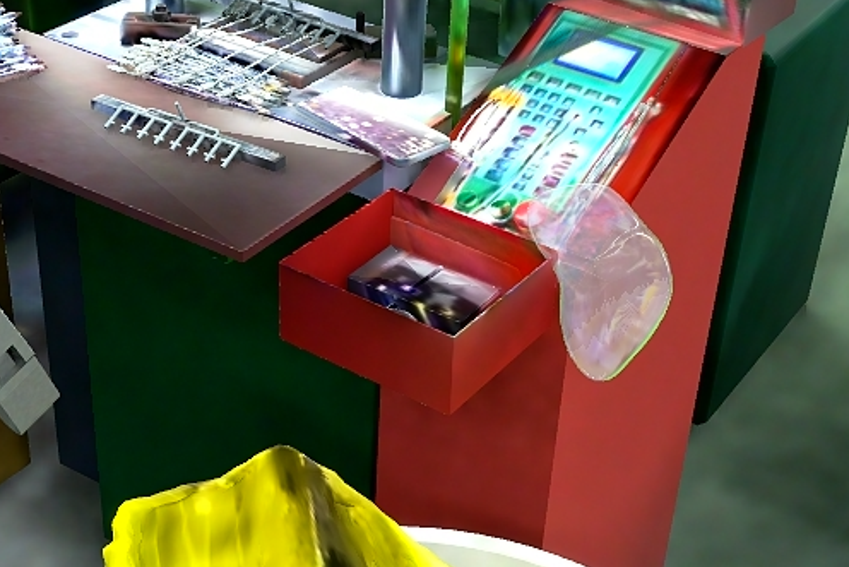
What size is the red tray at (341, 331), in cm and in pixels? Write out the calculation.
True size ~ 23.6 cm
Edge pixels: (306, 244), (528, 345)
Apparent size = sqrt((528 - 306)**2 + (345 - 244)**2) = 244 px
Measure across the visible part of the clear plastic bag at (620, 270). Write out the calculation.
True size ~ 10.8 cm
Edge pixels: (561, 289), (667, 256)
Apparent size = sqrt((667 - 561)**2 + (289 - 256)**2) = 111 px
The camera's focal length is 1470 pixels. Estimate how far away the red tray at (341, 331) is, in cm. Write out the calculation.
Distance from the camera = focal length * true size / apparent size = 1470 * 23.6 / 244 = 142.2 cm
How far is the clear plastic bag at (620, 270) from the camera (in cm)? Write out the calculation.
Distance from the camera = focal length * true size / apparent size = 1470 * 10.8 / 111 = 143.0 cm
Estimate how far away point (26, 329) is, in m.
2.558
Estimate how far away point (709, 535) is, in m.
2.219
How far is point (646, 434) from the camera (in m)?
1.800
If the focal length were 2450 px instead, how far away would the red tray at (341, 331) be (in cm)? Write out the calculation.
Distance from the camera = focal length * true size / apparent size = 2450 * 23.6 / 244 = 237.0 cm
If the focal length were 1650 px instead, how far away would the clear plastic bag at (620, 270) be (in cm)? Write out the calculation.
Distance from the camera = focal length * true size / apparent size = 1650 * 10.8 / 111 = 160.5 cm
